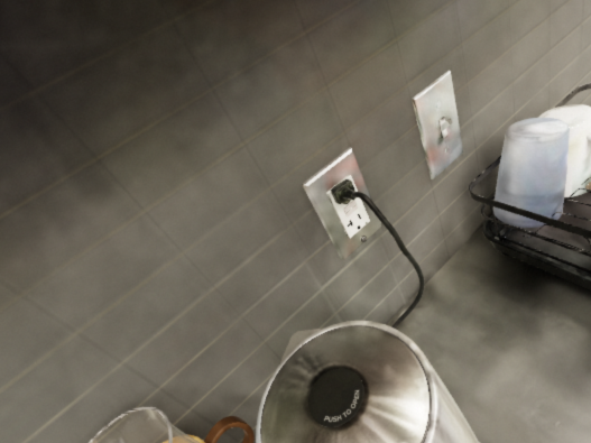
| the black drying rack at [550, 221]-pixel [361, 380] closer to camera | pixel [361, 380] |
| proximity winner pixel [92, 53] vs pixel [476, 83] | pixel [92, 53] |
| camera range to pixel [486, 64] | 45.4 cm |
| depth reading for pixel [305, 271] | 40.4 cm |
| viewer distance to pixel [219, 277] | 35.2 cm |
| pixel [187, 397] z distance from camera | 37.4 cm |
